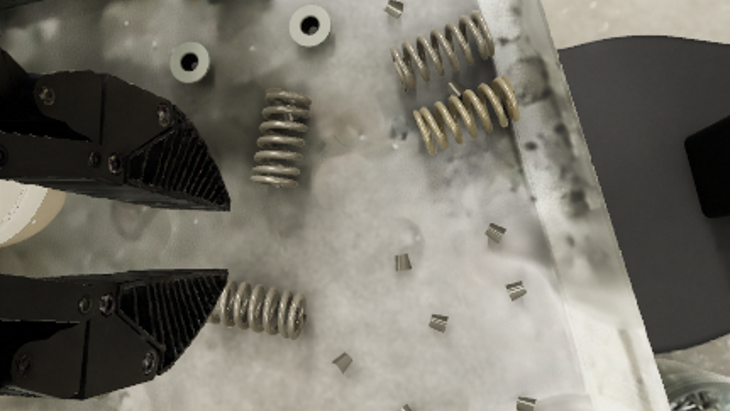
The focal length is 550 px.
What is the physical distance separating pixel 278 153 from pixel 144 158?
160 millimetres

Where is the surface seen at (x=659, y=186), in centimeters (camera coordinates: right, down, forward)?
(52.0, -3.3, 95.4)

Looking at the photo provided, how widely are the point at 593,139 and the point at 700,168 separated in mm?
177

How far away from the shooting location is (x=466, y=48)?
0.287m

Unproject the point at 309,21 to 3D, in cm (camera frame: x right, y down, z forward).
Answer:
(-3.2, -10.8, 32.4)

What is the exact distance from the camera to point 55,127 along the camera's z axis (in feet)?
0.383

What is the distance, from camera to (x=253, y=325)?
29.6 centimetres

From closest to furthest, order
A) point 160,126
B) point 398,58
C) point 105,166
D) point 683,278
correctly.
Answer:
point 105,166 → point 160,126 → point 398,58 → point 683,278

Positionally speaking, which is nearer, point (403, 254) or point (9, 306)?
point (9, 306)

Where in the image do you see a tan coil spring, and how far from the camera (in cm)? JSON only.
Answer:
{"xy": [453, 112], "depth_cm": 30.2}

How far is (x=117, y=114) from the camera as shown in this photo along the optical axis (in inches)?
5.11

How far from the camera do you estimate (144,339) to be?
14.2 centimetres

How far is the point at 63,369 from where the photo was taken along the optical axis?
0.114 m

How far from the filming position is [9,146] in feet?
0.326

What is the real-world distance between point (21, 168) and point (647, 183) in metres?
1.025

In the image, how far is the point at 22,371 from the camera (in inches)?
4.07

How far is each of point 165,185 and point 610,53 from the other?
1014 mm

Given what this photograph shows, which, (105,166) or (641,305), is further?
(641,305)
